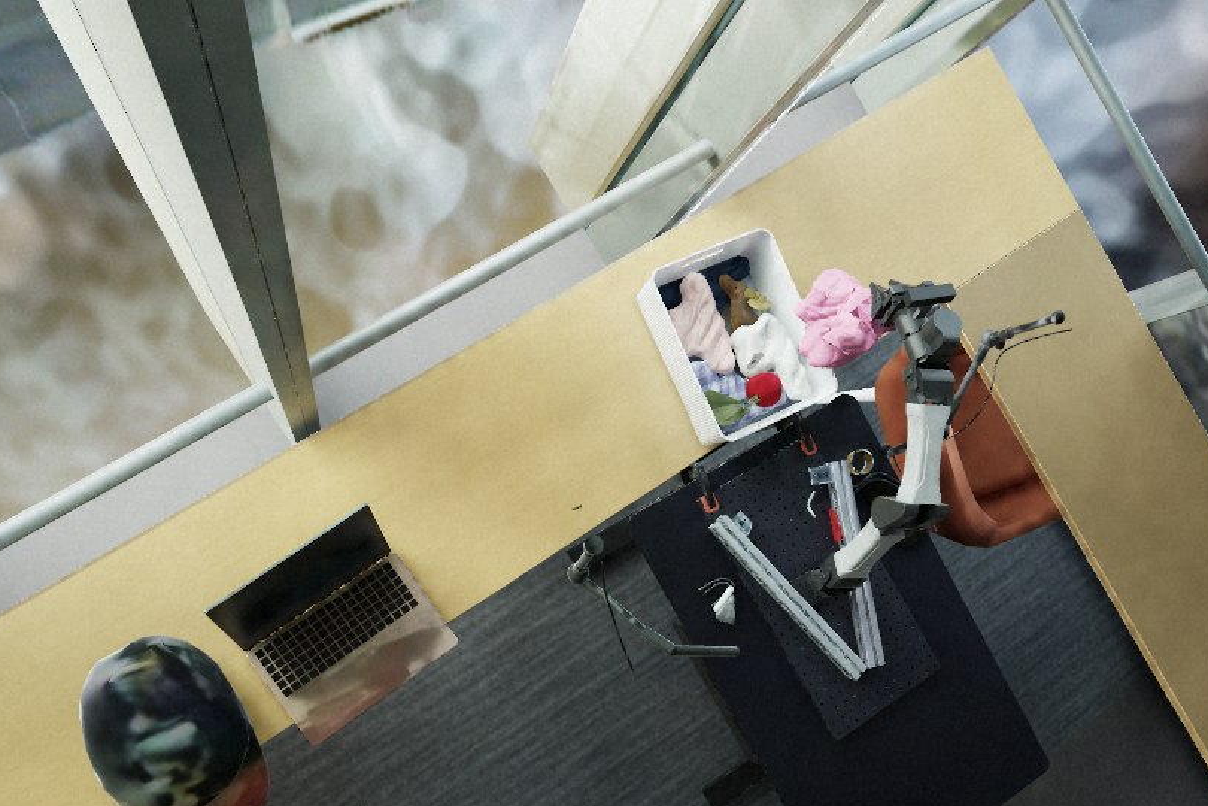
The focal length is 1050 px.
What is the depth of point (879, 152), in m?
2.464
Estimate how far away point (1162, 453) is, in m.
2.625
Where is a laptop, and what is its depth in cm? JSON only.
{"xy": [372, 658], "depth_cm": 204.3}
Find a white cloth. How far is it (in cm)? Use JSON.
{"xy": [753, 336], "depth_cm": 224.4}
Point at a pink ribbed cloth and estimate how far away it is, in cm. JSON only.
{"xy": [707, 335], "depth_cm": 222.6}
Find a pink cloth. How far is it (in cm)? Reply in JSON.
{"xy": [831, 311], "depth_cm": 214.0}
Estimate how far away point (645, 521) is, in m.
2.220
